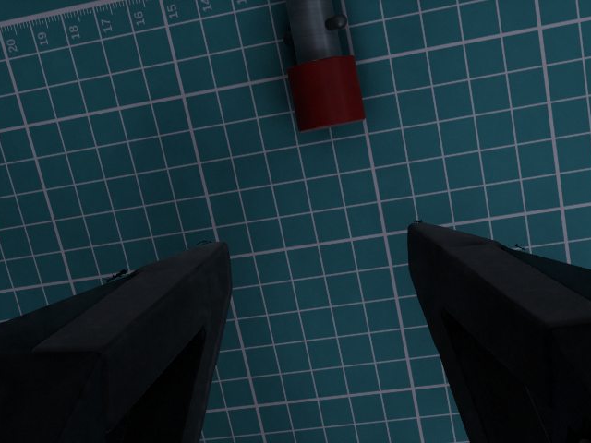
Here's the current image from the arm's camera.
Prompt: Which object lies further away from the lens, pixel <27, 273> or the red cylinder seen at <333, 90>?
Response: pixel <27, 273>

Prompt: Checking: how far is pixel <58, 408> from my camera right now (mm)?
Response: 88 mm

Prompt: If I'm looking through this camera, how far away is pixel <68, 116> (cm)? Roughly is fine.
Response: 24 cm

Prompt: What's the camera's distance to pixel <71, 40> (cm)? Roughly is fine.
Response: 24 cm

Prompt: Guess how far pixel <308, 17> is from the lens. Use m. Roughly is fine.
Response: 0.21 m

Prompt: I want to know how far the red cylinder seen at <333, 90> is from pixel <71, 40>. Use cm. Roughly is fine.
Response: 8 cm

